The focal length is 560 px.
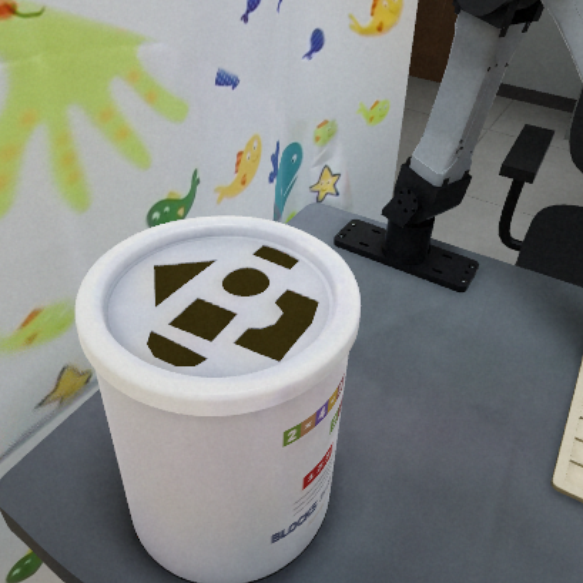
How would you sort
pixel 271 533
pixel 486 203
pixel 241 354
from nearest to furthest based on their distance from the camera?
pixel 241 354 → pixel 271 533 → pixel 486 203

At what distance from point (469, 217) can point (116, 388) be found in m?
2.154

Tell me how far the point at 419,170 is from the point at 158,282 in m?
0.364

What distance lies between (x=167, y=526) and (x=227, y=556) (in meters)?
0.050

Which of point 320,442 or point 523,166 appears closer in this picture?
point 320,442

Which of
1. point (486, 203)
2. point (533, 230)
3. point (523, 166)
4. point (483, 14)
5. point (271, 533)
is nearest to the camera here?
point (271, 533)

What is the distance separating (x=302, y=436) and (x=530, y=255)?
1056 millimetres

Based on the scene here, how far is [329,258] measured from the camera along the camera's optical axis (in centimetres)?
40.1

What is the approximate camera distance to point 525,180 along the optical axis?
1.124 meters

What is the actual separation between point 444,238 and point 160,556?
188.6 centimetres

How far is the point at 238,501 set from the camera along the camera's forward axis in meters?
0.375

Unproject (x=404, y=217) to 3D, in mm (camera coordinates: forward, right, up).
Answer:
(702, 143, 95)

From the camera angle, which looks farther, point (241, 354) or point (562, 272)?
point (562, 272)

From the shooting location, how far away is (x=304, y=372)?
1.043 feet

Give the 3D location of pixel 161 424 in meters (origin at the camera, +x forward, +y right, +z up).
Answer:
(0.330, -0.074, -0.075)

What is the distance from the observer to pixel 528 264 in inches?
48.33

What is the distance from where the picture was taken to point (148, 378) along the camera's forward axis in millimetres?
310

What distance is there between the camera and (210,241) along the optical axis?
16.85 inches

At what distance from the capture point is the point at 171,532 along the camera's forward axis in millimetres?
410

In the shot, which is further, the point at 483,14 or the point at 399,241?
the point at 399,241

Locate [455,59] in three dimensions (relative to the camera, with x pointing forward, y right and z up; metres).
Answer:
(0.573, 0.174, 0.247)

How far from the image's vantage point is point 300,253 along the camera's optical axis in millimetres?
417

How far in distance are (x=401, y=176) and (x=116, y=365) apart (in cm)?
47.8
